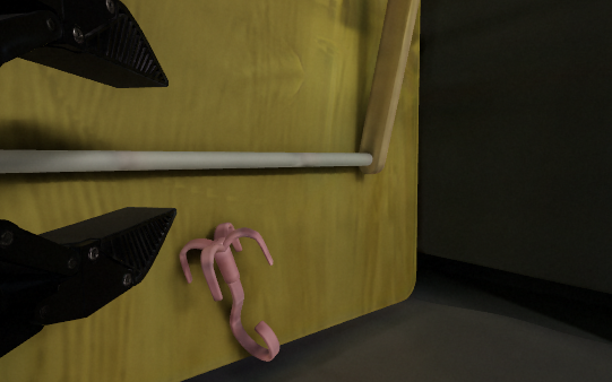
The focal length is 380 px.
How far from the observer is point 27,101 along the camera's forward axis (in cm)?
21.4

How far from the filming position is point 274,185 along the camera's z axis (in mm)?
334

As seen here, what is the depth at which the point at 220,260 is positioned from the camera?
271 millimetres

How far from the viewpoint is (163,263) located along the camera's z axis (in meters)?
0.27

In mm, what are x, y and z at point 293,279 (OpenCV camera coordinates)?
(-12, 84, 356)

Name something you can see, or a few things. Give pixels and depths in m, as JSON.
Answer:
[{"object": "wooden clothes rack", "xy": [42, 159], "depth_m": 0.203}, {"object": "pink hook", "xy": [224, 229], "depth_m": 0.281}]

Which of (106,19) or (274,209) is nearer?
(106,19)

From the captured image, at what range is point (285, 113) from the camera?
0.34 meters

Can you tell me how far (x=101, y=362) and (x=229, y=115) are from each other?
0.20 meters

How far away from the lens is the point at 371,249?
1.402 ft

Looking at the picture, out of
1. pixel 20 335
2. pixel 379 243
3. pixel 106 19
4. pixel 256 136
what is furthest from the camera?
pixel 379 243

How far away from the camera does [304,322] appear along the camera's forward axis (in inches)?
14.53

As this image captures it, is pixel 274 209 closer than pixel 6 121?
No

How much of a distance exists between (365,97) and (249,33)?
0.15 m

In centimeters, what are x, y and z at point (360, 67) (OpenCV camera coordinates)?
(5.7, -13.0, 39.5)

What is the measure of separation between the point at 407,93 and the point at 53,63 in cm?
39.0

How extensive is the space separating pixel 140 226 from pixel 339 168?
10.16 inches

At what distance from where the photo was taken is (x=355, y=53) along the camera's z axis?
1.279ft
